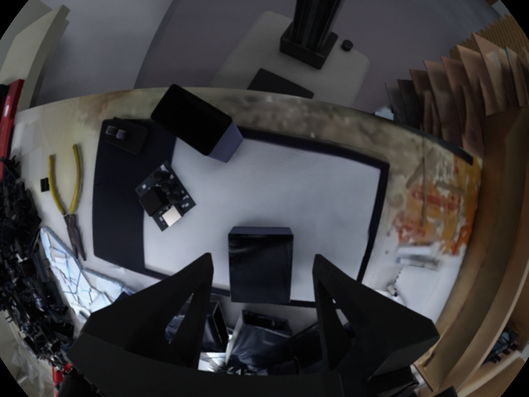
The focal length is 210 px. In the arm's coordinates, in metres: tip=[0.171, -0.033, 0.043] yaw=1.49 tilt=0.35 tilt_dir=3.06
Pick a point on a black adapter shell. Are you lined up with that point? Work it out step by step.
Black adapter shell: at (215, 144)
Going straight down, the gripper lands at: (263, 252)
Offset right in the picture ≈ -0.023 m
Offset up in the picture ≈ 0.063 m
Picture right, in the arm's axes = (cos(yaw), sin(yaw)) = (cos(1.49), sin(1.49)) = (0.081, 0.997)
Picture up, in the arm's axes = (-sin(yaw), cos(yaw)) = (-0.997, 0.081)
Move = offset right × picture right + offset up × picture up = -0.023 × (0.081, 0.997) + 0.063 × (-0.997, 0.081) = (-0.065, -0.018) m
Goal = tip + move = (0.171, -0.033) + (-0.065, -0.018) = (0.106, -0.051) m
Length of the move = √((-0.065)² + (-0.018)²) = 0.067 m
Lined up (within 0.02 m)? 0.067 ≥ 0.02, so no
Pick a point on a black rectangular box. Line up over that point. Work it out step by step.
Black rectangular box: at (252, 276)
Going straight down, the gripper lands at: (263, 252)
Offset right in the picture ≈ -0.007 m
Offset up in the picture ≈ -0.017 m
Picture right, in the arm's axes = (cos(yaw), sin(yaw)) = (cos(1.49), sin(1.49)) = (0.081, 0.997)
Picture up, in the arm's axes = (-sin(yaw), cos(yaw)) = (-0.997, 0.081)
Move = offset right × picture right + offset up × picture up = -0.007 × (0.081, 0.997) + (-0.017) × (-0.997, 0.081) = (0.016, -0.008) m
Goal = tip + move = (0.171, -0.033) + (0.016, -0.008) = (0.187, -0.041) m
Length of the move = √(0.016² + (-0.008)²) = 0.018 m
Already lined up (within 0.02 m)? 0.018 < 0.02, so yes
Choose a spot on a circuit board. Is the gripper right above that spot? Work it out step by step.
Circuit board: at (164, 191)
Going straight down, the gripper lands at: (263, 252)
Offset right in the picture ≈ -0.070 m
Offset up in the picture ≈ 0.038 m
Picture right, in the arm's axes = (cos(yaw), sin(yaw)) = (cos(1.49), sin(1.49)) = (0.081, 0.997)
Picture up, in the arm's axes = (-sin(yaw), cos(yaw)) = (-0.997, 0.081)
Move = offset right × picture right + offset up × picture up = -0.070 × (0.081, 0.997) + 0.038 × (-0.997, 0.081) = (-0.044, -0.067) m
Goal = tip + move = (0.171, -0.033) + (-0.044, -0.067) = (0.127, -0.100) m
Length of the move = √((-0.044)² + (-0.067)²) = 0.080 m
Lined up (within 0.02 m)? 0.080 ≥ 0.02, so no
